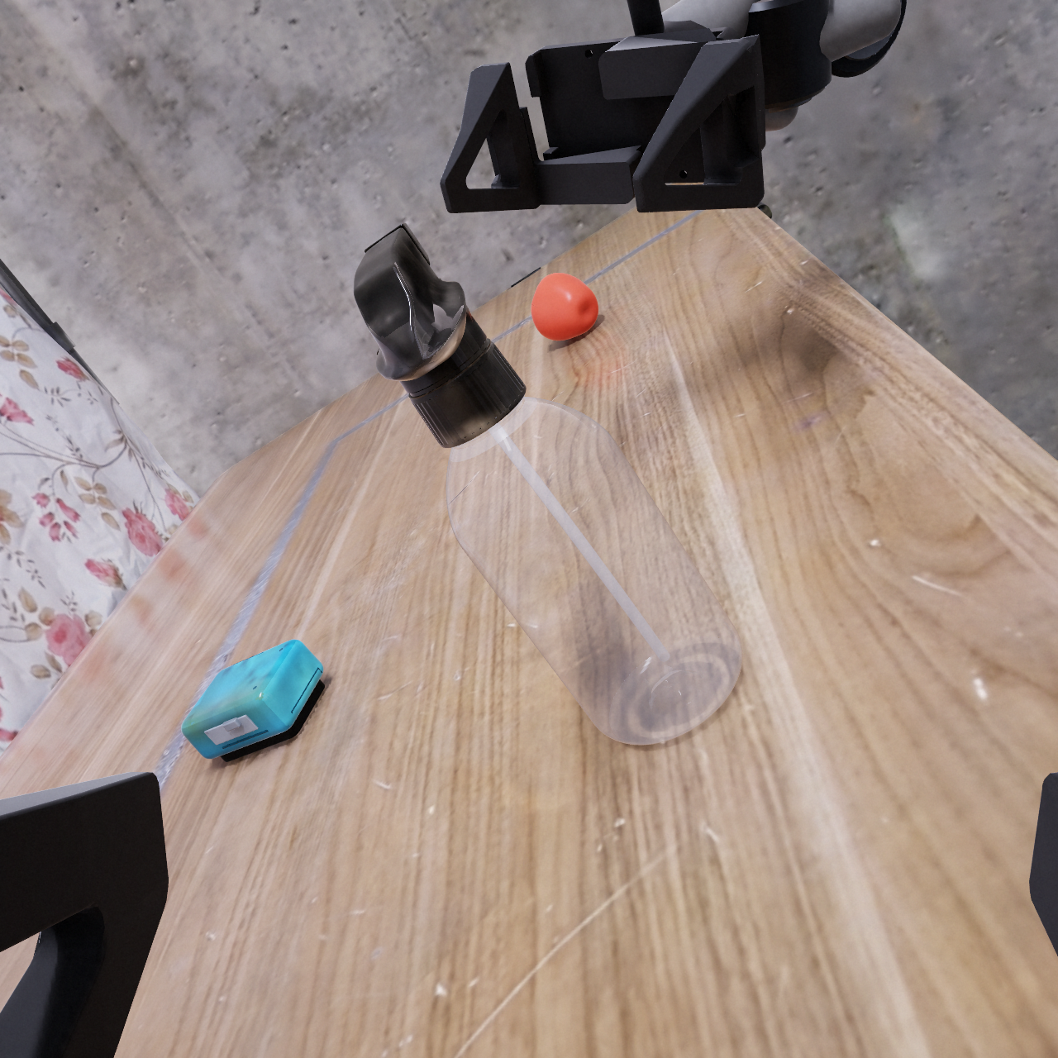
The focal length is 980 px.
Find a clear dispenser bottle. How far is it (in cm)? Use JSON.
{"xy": [658, 674], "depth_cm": 31.2}
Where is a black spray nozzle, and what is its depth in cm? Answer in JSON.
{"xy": [438, 383], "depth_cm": 28.7}
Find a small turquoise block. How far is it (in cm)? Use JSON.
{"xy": [266, 698], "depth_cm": 49.4}
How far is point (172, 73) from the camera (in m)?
1.131
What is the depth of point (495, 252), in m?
1.205
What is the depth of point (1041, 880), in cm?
9.9
